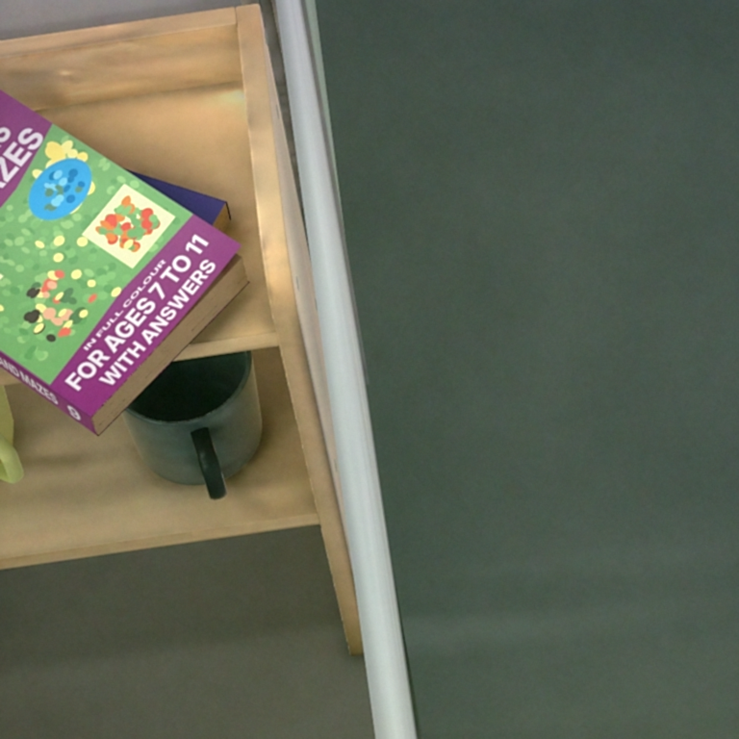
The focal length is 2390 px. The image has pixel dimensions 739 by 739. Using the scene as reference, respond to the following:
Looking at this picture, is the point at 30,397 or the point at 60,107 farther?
the point at 30,397

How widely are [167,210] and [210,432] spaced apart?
20.2cm

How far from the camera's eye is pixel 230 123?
145.7 cm

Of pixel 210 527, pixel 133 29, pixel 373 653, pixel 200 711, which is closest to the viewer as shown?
pixel 373 653

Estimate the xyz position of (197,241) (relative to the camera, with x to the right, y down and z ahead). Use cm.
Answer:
(-9.7, -7.2, 134.5)

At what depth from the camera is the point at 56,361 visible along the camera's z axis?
1324 millimetres

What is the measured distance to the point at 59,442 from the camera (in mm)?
1600

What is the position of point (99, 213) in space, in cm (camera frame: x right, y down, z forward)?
(-15.4, -8.9, 136.6)

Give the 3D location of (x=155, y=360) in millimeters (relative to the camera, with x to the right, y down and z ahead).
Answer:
(-119, -5, 1329)

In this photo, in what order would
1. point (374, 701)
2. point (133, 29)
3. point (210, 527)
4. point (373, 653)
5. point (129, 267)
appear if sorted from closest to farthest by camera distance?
point (374, 701)
point (373, 653)
point (129, 267)
point (133, 29)
point (210, 527)

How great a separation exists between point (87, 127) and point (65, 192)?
0.331 ft

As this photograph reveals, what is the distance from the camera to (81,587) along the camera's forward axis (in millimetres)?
1788

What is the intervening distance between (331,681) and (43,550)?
0.901 feet

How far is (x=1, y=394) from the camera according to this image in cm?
154.3

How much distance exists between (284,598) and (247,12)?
509 millimetres

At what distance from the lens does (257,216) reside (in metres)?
1.418

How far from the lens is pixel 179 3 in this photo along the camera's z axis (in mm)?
1538

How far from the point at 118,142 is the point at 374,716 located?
2.569 ft

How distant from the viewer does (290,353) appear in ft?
4.561

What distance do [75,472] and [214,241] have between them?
30.1cm

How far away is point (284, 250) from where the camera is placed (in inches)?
52.85

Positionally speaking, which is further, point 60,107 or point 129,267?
point 60,107
